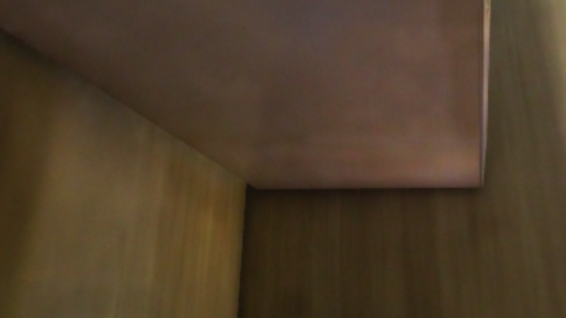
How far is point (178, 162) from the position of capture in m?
0.240

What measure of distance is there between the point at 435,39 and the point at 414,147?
0.086m

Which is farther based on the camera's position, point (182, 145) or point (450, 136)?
point (182, 145)

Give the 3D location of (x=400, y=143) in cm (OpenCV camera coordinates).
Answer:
(5.4, -0.7, 20.5)

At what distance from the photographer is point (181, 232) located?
23.6 centimetres

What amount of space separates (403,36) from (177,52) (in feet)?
0.240

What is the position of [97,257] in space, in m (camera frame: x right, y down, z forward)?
(-0.080, 0.042, 0.178)

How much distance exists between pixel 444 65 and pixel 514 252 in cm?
14.6

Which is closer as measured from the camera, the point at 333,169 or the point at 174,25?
the point at 174,25

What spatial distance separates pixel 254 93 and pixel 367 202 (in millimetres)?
137

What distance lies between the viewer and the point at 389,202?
273 millimetres

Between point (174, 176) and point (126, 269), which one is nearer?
point (126, 269)

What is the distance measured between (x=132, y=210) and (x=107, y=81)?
0.210ft

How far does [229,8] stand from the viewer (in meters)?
0.122

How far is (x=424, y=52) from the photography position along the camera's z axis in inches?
5.34

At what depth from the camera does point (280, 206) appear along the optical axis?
300 millimetres

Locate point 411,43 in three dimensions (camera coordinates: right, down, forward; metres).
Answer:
(0.037, -0.034, 0.131)

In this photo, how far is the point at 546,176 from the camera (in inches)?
9.72

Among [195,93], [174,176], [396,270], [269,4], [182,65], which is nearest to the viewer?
[269,4]

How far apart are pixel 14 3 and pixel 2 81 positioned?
0.033 metres

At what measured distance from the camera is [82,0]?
123mm

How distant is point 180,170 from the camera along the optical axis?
0.790ft

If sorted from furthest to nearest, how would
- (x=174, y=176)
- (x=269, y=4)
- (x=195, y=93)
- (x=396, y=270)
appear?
(x=396, y=270) → (x=174, y=176) → (x=195, y=93) → (x=269, y=4)
